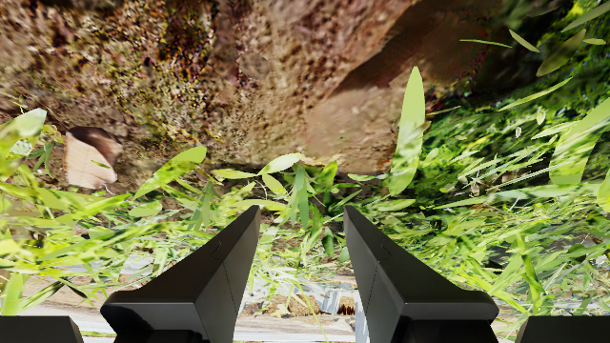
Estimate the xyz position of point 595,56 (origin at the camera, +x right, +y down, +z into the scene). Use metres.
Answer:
(0.134, -0.053, 0.132)

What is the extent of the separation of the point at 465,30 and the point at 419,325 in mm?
114

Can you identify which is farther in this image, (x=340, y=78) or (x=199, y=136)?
(x=199, y=136)

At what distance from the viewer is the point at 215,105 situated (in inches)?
5.62

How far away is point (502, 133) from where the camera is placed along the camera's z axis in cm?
15.8

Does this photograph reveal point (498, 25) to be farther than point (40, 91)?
No

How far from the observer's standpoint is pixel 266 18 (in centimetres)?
11.1

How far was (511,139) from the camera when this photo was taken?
161 millimetres

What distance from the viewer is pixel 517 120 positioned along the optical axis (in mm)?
151

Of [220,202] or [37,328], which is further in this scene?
[220,202]

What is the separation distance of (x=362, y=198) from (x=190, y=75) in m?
0.132

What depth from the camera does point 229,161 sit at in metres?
0.175

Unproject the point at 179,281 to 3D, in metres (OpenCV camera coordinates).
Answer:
(-0.039, 0.034, 0.089)

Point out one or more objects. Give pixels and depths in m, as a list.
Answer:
- brown dry leaf [106, 153]: 0.174 m

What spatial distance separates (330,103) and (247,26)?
0.166 feet

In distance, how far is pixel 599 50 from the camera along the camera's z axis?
132mm

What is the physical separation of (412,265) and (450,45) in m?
0.093

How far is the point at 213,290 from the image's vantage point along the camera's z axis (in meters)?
0.095
